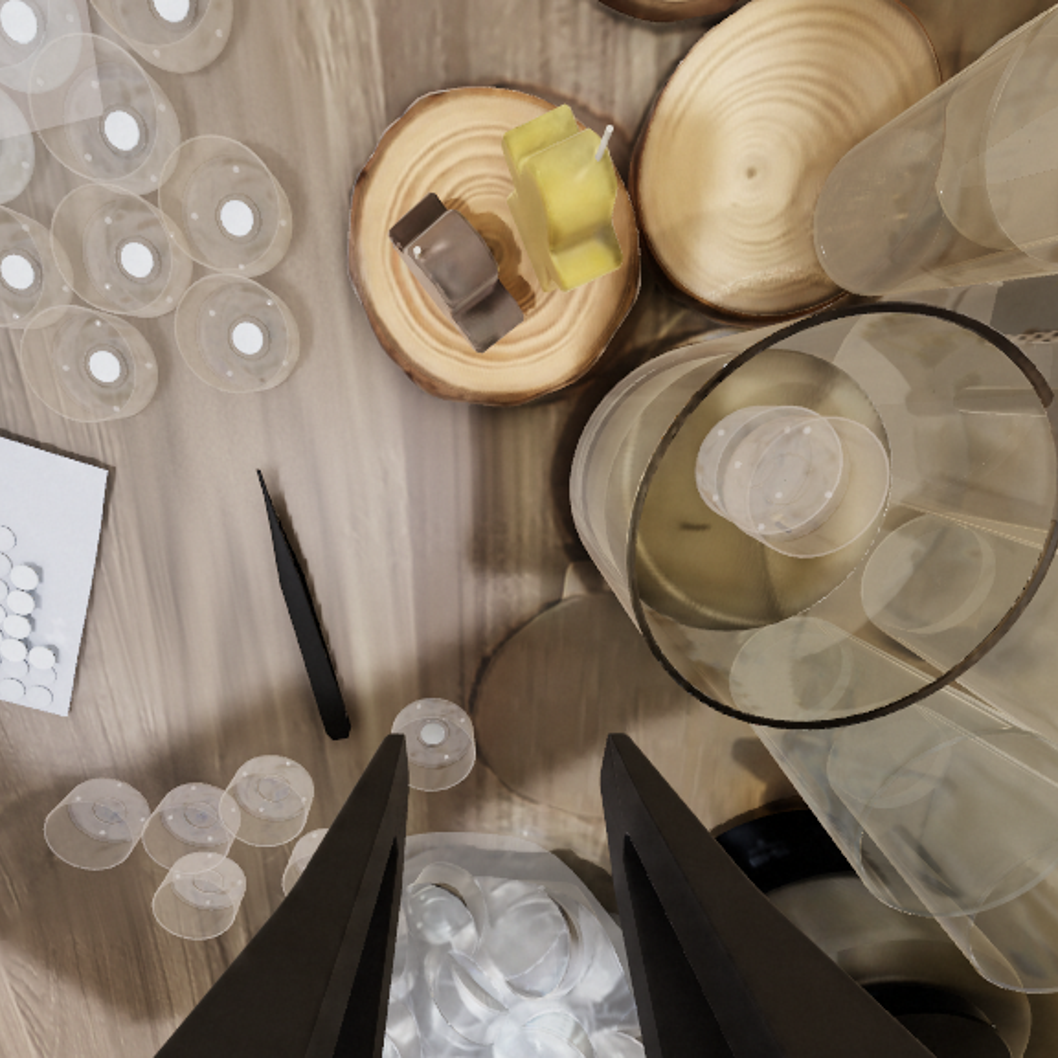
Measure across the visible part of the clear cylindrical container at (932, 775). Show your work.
Actual span: about 5.9 cm
Endpoints: (837, 844), (1011, 719)
Span in pixels = sqrt((1011 - 837)^2 + (844 - 719)^2) = 214 px
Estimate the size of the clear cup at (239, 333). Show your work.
Actual span: about 4.0 cm
Endpoints: (174, 333), (299, 333)
Span in pixels = 299 - 174 = 125 px
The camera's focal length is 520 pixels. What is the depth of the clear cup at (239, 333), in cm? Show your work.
Depth = focal length * actual span / span in pixels = 520 * 4.0 / 125 = 16.6 cm
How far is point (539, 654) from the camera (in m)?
0.22
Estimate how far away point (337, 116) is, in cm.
16.7
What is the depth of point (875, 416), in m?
0.16
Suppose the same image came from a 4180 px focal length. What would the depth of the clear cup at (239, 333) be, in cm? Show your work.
Depth = focal length * actual span / span in pixels = 4180 * 4.0 / 125 = 133.8 cm
